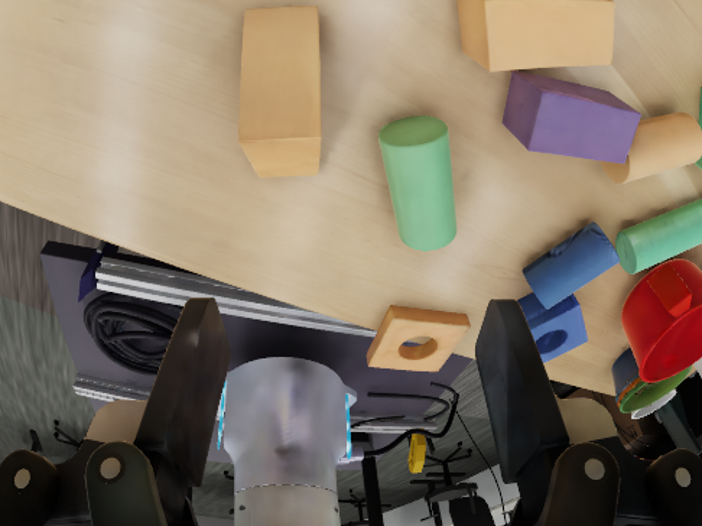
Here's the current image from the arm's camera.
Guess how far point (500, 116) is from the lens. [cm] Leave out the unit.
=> 22.6
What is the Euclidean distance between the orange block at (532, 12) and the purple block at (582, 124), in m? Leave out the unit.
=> 0.073
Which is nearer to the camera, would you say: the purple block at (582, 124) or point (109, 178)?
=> purple block at (582, 124)
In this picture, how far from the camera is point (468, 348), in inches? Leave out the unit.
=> 15.6
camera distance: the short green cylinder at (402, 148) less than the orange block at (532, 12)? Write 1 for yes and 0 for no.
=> 0
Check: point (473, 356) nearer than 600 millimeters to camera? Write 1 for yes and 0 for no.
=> 1
